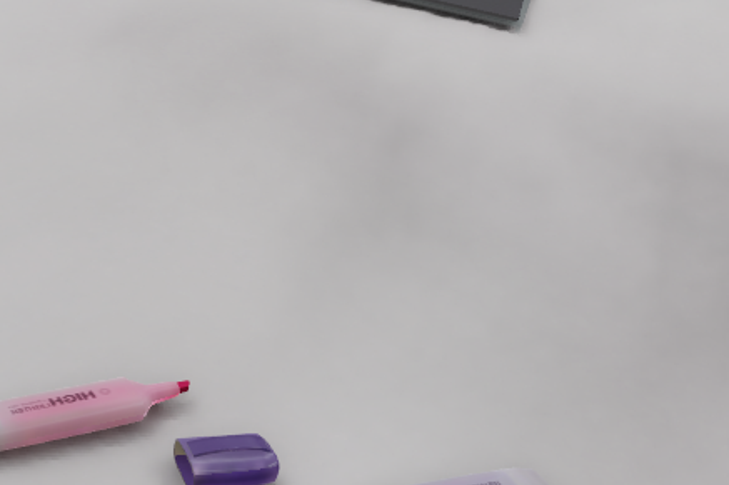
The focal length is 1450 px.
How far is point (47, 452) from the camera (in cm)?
60.2
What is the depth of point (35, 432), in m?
0.596
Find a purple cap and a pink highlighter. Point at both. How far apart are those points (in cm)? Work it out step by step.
Purple cap: at (197, 455), depth ≈ 58.5 cm
Pink highlighter: at (107, 404), depth ≈ 61.2 cm
Offset in the image plane ≈ 4.3 cm
Depth offset = 61.2 − 58.5 = 2.7 cm
Distance = √(offset in the image plane² + depth offset²) = √(4.3² + 2.7²) = 5.1 cm
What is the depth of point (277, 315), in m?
0.707
